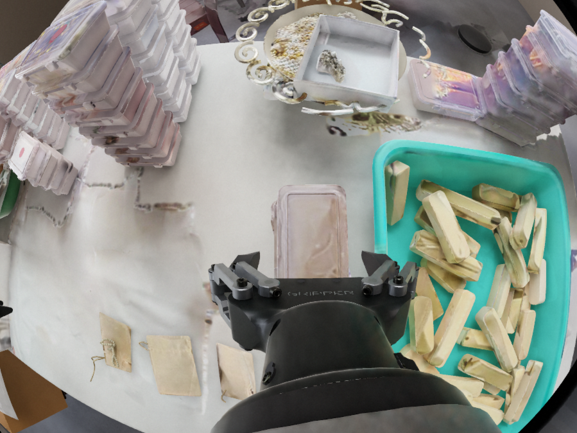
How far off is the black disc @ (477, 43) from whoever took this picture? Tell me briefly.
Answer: The camera is 107.8 cm from the black disc @ (477, 43).
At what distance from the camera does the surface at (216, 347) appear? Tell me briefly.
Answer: The surface at (216, 347) sits about 31.0 cm away.
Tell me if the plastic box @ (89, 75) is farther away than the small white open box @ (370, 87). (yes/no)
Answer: no
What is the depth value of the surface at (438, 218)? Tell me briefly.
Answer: It's 26.9 cm away.
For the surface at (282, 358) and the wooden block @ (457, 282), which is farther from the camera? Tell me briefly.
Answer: The more distant is the wooden block @ (457, 282).
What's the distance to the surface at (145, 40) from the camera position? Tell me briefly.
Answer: Depth: 21.2 cm.
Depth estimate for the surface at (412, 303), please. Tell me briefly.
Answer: About 27.5 cm from the camera.
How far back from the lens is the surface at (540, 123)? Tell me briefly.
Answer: I'd estimate 27.1 cm.
